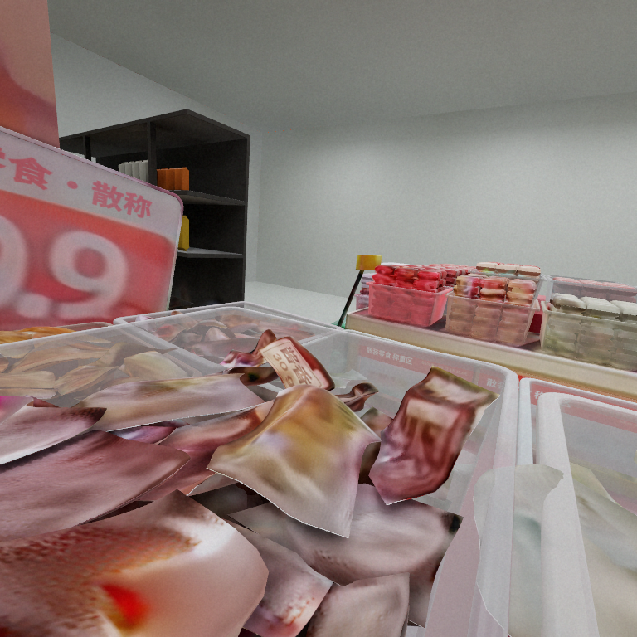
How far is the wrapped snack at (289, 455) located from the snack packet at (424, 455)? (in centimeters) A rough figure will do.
10

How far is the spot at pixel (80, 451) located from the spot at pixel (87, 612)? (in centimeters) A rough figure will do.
9

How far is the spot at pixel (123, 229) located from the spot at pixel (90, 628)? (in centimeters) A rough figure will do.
62

